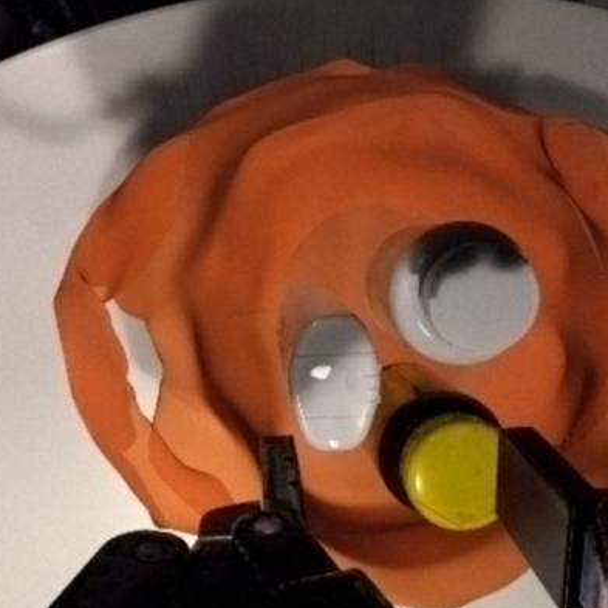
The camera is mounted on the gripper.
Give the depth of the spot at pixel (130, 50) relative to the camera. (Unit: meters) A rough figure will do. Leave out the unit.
0.35
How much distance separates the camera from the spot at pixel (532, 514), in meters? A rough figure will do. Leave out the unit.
0.15
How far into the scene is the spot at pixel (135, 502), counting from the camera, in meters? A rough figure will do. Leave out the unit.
0.37
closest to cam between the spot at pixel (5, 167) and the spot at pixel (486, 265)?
spot at pixel (486, 265)
